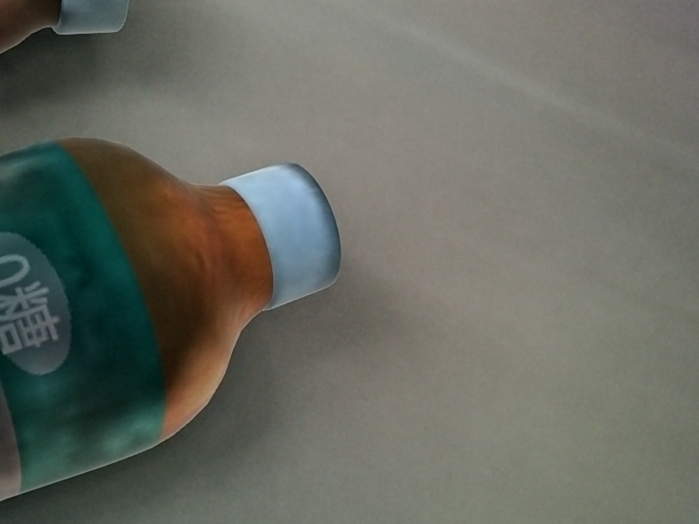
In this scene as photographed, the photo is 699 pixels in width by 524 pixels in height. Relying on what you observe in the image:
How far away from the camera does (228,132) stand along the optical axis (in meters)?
0.295

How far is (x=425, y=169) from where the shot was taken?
1.005 ft

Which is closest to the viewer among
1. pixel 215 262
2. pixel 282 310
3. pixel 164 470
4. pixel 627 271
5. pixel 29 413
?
pixel 29 413

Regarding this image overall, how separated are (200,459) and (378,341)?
54 millimetres

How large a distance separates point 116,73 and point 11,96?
0.028m

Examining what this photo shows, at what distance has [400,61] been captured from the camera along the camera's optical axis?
0.324 meters

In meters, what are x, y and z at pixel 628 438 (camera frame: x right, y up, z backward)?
(0.070, -0.044, -0.280)

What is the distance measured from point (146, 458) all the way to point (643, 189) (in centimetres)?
16.5

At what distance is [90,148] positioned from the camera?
21.2 centimetres

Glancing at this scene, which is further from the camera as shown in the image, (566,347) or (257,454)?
(566,347)

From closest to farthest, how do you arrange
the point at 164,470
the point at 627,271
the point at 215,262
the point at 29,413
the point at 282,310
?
the point at 29,413 < the point at 215,262 < the point at 164,470 < the point at 282,310 < the point at 627,271

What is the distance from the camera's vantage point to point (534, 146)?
321mm

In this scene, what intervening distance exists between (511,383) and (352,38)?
0.112m

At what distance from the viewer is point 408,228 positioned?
0.295 m

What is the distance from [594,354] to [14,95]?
16.3cm

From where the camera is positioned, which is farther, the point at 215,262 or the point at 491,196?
the point at 491,196

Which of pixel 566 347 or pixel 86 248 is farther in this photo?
pixel 566 347

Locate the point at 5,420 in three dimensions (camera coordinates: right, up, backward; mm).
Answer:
(-58, -27, -190)

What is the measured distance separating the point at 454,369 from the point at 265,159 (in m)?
0.074

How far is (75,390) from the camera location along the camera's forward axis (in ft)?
0.637

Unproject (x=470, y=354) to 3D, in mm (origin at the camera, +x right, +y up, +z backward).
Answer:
(30, -23, -281)

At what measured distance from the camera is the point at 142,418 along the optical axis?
20.6cm

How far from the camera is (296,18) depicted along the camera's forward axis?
322mm
